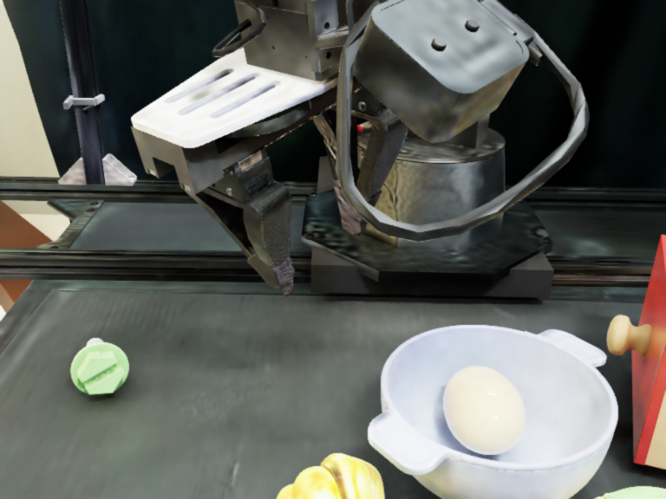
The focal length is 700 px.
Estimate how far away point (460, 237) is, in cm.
54.7
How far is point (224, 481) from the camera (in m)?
0.377
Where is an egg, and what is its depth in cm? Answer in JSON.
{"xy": [499, 412], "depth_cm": 37.0}
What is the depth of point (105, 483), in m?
0.374
